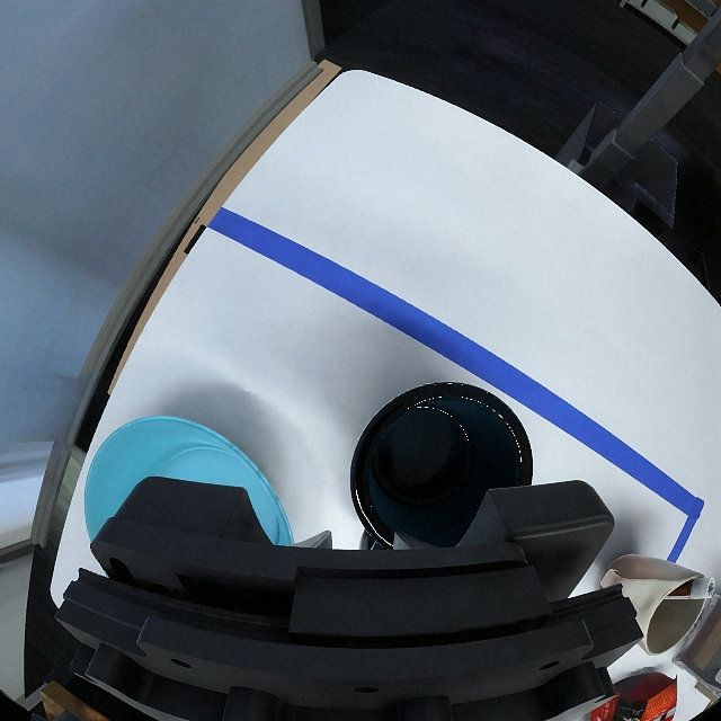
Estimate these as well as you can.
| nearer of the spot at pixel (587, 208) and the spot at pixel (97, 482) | spot at pixel (97, 482) |
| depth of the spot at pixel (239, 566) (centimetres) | 3.5 |
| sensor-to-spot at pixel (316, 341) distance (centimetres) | 28.0 |
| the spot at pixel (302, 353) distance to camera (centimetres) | 27.9 |
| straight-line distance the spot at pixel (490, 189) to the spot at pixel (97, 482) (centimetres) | 42.4 |
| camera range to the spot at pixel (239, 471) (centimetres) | 26.3 |
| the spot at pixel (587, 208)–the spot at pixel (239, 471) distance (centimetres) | 41.7 |
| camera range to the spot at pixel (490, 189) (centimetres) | 29.5 |
